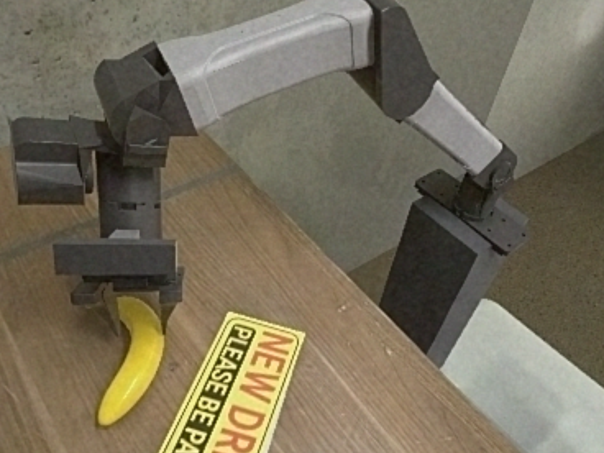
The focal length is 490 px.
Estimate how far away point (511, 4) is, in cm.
138.4
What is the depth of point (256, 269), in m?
0.674
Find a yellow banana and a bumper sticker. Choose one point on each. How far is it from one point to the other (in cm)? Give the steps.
Yellow banana: pixel (151, 345), depth ≈ 54.4 cm
Bumper sticker: pixel (253, 356), depth ≈ 58.4 cm
Gap across the image ≈ 10.7 cm
Depth gap = 58.4 − 54.4 = 4.0 cm
Distance = √(gap across the image² + depth gap²) = √(10.7² + 4.0²) = 11.4 cm
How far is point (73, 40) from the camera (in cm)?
73.2
